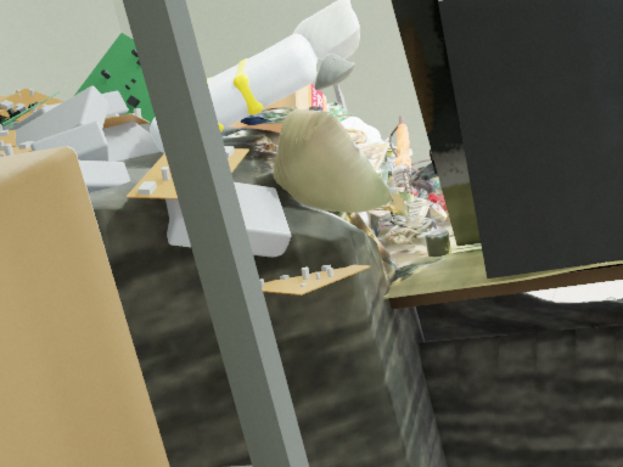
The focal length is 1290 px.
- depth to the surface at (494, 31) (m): 2.01
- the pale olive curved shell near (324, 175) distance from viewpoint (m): 2.11
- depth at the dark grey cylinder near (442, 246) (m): 2.31
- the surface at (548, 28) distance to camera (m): 1.99
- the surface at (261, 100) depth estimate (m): 2.19
